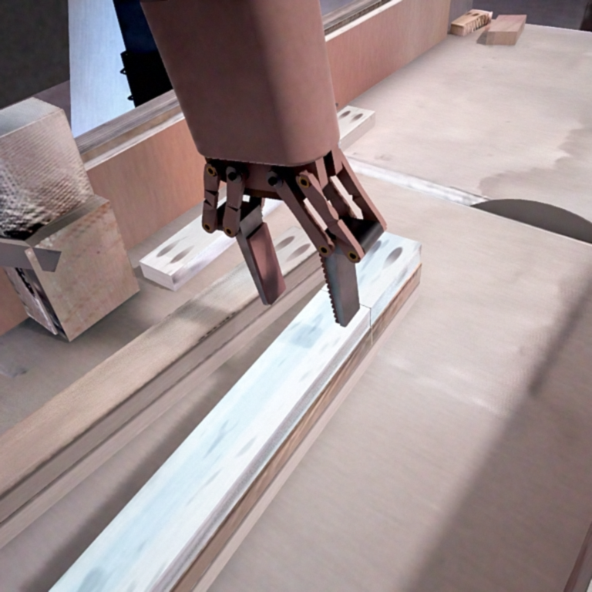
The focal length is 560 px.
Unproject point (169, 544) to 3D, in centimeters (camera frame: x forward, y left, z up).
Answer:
(28.8, 6.6, -12.9)

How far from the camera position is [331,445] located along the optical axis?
1.295ft

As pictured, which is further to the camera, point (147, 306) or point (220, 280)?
point (147, 306)

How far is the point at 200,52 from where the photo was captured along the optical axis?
0.848ft

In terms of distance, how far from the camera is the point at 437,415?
0.41 m

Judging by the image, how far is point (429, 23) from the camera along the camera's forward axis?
0.92 meters

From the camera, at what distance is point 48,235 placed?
0.43 m

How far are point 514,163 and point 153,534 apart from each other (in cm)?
56.8

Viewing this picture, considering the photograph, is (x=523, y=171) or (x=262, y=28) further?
(x=523, y=171)

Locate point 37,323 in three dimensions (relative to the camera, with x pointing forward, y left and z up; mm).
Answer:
(512, 238, -25)

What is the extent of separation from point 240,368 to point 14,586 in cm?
20.8

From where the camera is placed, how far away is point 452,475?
1.216 ft

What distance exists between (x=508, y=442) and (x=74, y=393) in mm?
306

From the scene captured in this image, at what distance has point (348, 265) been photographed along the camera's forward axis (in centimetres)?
33.1

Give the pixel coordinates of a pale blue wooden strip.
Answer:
(250, 418)

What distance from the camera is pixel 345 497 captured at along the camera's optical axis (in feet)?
1.20

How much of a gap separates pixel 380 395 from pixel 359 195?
0.586 feet

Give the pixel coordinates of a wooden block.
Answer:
(89, 282)

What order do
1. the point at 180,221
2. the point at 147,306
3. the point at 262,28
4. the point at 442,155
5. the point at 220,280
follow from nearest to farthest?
the point at 262,28 < the point at 220,280 < the point at 147,306 < the point at 180,221 < the point at 442,155
